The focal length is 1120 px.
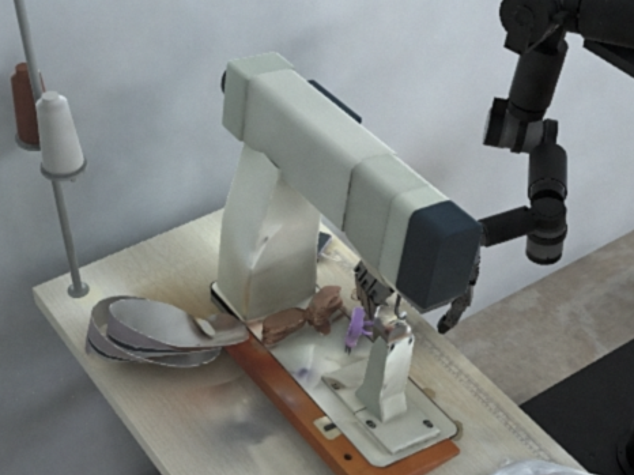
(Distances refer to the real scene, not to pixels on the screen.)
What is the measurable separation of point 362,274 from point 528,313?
1373mm

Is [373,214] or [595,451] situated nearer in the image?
[373,214]

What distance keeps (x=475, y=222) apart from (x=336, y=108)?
0.342 metres

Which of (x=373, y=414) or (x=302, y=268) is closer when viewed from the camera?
(x=373, y=414)

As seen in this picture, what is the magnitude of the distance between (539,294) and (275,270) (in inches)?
57.97

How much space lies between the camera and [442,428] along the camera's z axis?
182.6 cm

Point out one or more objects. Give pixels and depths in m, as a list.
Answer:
- grey shoe uppers (180, 330): 1.952 m
- white sewing machine (400, 217): 1.588 m

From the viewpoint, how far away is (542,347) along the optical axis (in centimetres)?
305.4

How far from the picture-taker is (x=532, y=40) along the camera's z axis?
1.878m

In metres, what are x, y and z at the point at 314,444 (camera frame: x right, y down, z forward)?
(-0.003, 0.333, 1.786)

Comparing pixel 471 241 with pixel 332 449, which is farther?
pixel 332 449

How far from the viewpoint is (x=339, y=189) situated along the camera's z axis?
1691mm

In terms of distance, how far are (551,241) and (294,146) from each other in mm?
504

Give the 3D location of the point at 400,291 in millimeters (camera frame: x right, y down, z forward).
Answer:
(123, 80, 1636)

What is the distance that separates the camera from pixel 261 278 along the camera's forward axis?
76.03 inches

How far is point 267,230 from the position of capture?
1.875 metres

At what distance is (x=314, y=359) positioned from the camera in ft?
6.314

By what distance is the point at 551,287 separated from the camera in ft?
10.622
